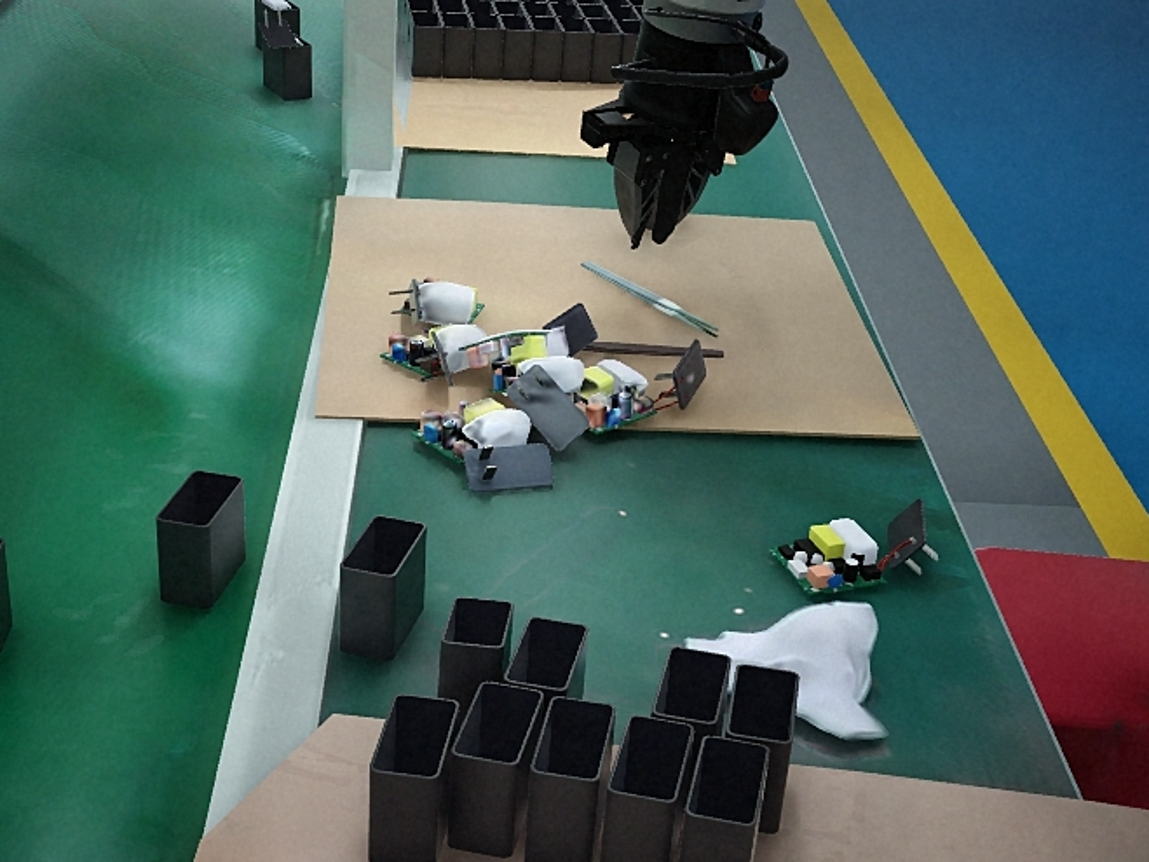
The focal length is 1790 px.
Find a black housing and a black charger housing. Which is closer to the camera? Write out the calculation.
Black housing: at (414, 756), depth ≈ 77.6 cm
Black charger housing: at (391, 611), depth ≈ 86.5 cm
Comparison: 77.6 < 86.5
Answer: black housing
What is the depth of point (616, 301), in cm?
128.0
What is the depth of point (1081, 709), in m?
1.399
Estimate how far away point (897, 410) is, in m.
1.153
